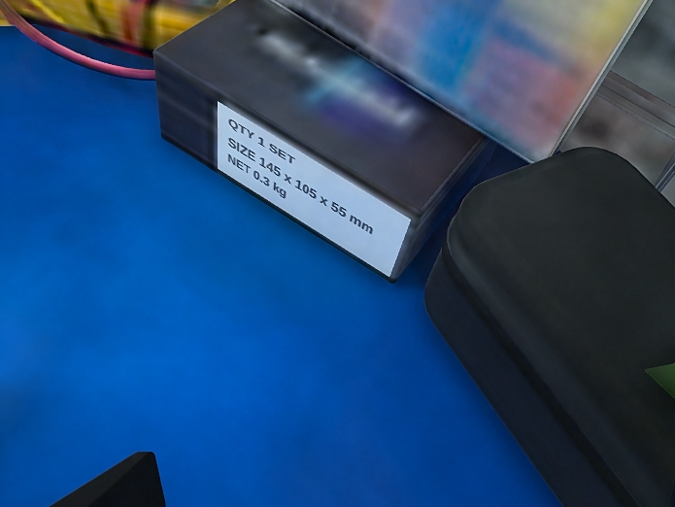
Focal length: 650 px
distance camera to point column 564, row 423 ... 8.8 in
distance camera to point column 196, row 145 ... 12.5 in
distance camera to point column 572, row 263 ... 9.0 in
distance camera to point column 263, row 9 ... 12.6 in
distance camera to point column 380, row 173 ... 10.5 in
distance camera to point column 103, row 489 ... 3.8 in
